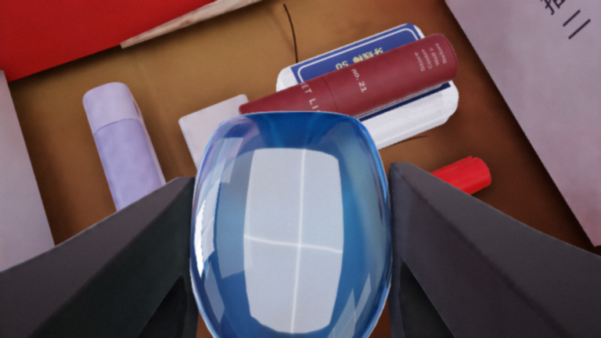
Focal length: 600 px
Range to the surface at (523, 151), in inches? 11.4 in
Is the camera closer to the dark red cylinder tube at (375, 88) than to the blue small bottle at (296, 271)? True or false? false
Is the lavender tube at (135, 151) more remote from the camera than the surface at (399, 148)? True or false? false
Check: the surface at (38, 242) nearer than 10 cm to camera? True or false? false
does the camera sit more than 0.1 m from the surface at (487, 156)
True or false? true
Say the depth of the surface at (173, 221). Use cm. 6.9 cm
